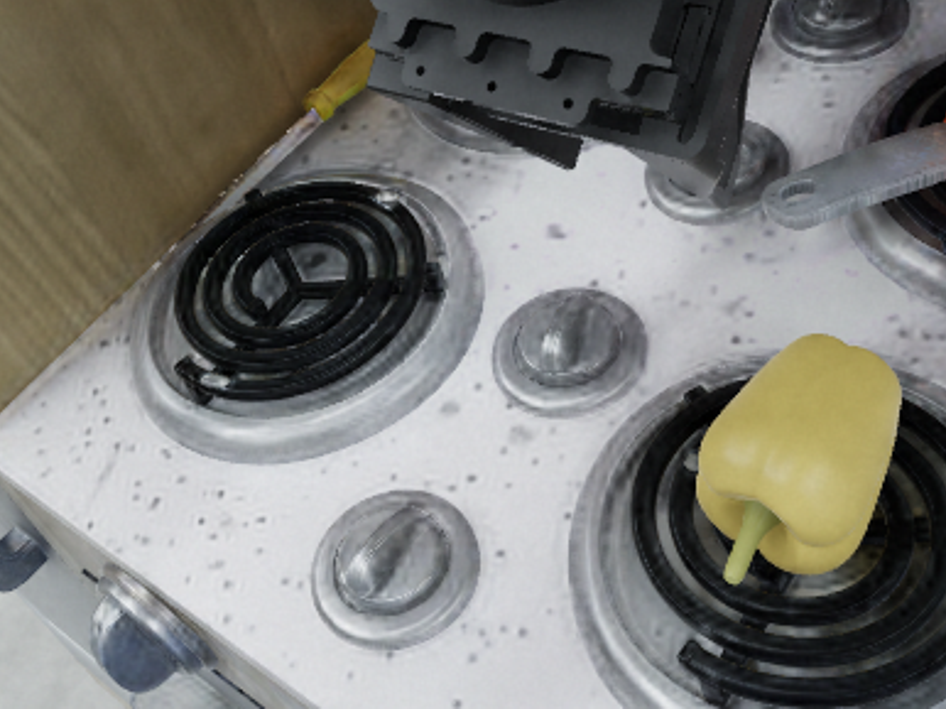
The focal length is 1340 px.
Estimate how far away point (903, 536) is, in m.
0.361
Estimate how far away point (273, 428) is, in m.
0.456
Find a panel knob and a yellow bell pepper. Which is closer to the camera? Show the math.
Panel knob: pixel (150, 648), depth ~ 48.8 cm
Yellow bell pepper: pixel (778, 452), depth ~ 33.8 cm
Compare the depths: 33.8 < 48.8
Answer: yellow bell pepper
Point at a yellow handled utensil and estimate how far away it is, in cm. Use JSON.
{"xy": [332, 91], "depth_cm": 57.4}
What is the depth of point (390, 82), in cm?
34.1
